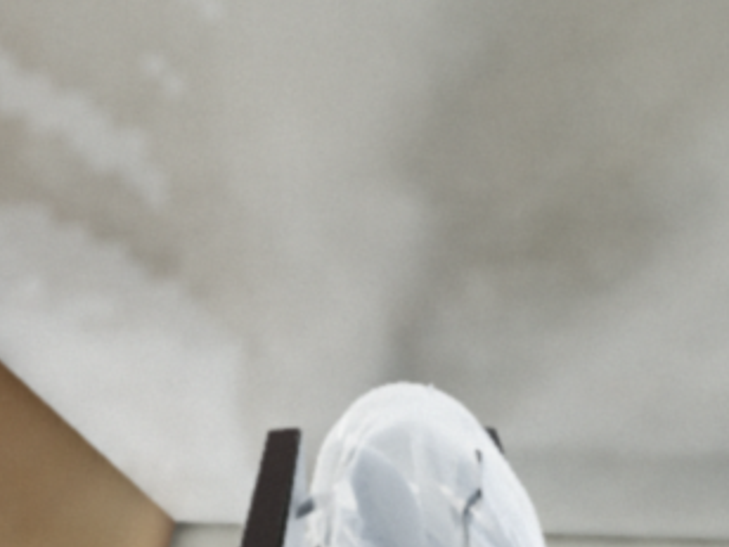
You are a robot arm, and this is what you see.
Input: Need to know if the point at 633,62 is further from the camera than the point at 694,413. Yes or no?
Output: No.
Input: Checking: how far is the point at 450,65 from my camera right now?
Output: I'd estimate 0.058 m.
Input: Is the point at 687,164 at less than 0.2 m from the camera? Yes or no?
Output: Yes.
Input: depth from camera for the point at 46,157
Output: About 0.074 m.
